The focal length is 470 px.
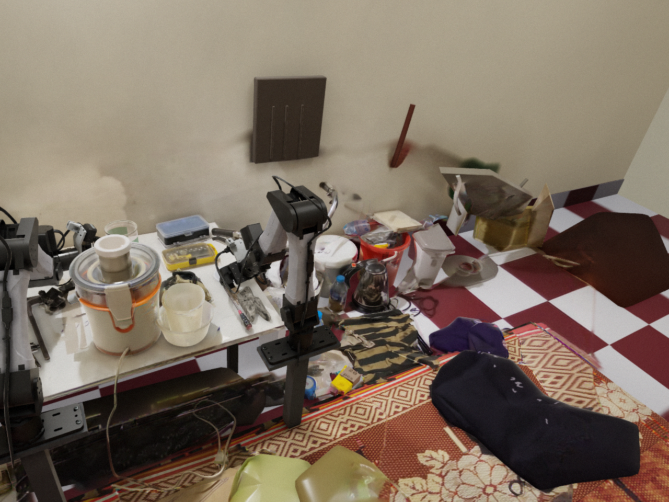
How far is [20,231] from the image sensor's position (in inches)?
37.41

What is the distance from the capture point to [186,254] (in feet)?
4.923

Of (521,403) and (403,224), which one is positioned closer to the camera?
(521,403)

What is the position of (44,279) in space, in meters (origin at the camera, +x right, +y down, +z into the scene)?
(-0.699, 0.069, 1.137)

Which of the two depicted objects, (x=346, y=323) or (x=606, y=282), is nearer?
(x=346, y=323)

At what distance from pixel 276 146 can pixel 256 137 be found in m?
0.086

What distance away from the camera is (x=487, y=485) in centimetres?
132.4

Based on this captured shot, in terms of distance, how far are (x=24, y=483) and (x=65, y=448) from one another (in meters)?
0.115

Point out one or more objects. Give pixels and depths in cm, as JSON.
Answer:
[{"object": "white tapered container", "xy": [428, 247], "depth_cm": 198.5}, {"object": "purple cloth", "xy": [452, 338], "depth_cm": 174.8}, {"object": "black jacket", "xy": [551, 447], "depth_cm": 139.5}, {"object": "translucent plastic container", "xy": [186, 312], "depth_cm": 115.7}]

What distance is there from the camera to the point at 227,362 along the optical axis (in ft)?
5.169

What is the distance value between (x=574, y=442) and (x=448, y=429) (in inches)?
14.58

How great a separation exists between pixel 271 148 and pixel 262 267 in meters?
0.540

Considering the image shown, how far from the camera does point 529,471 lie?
133.9 centimetres

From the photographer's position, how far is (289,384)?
1.317 metres

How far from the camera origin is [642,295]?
2263 mm

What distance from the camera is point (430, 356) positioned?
1737 millimetres

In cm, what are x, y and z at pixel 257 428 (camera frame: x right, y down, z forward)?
(-22.8, 52.9, 140.6)

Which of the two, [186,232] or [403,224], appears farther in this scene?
[403,224]
